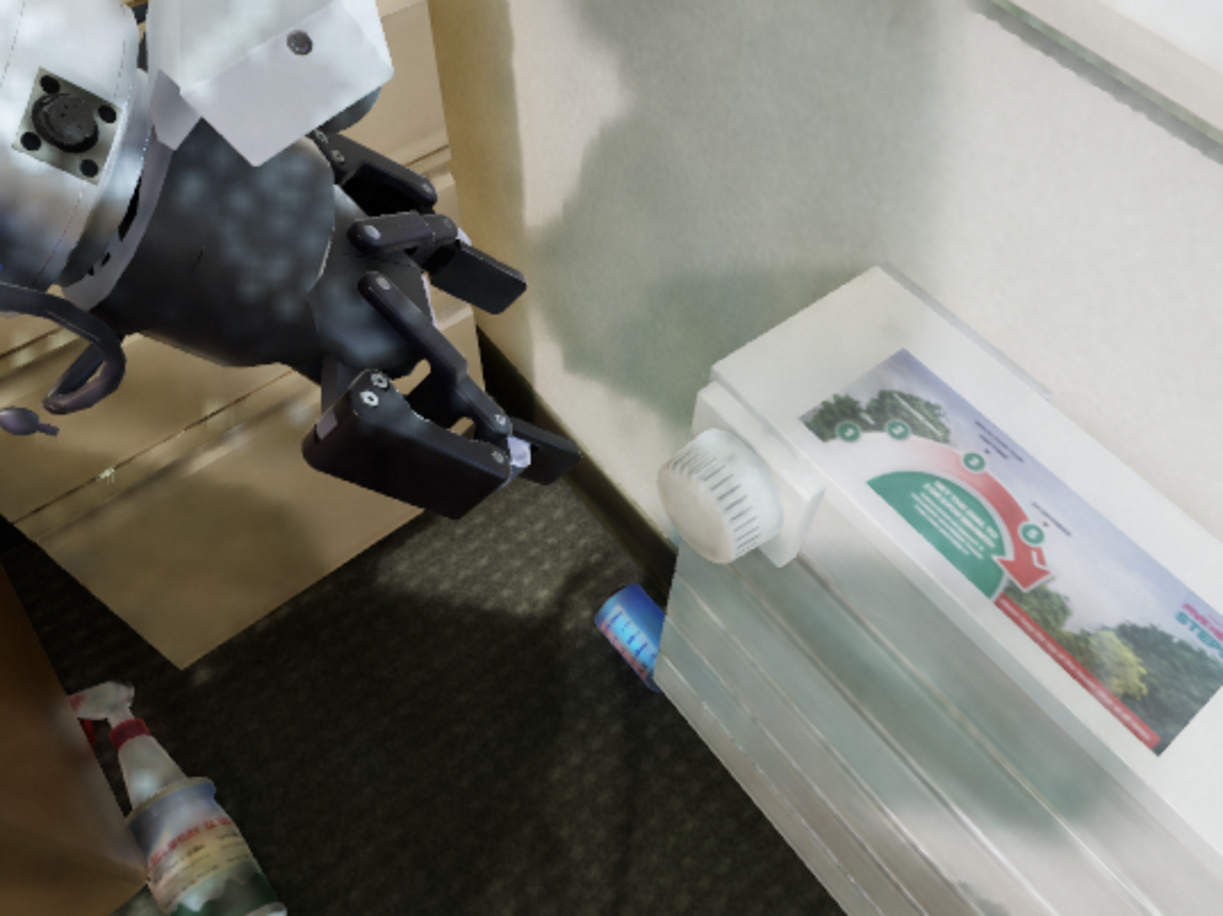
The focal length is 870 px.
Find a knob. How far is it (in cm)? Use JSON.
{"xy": [709, 518], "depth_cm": 41.7}
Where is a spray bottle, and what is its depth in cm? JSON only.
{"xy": [215, 869], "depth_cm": 77.8}
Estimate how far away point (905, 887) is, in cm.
58.3
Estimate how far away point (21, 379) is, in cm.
54.5
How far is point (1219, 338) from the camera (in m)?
0.356
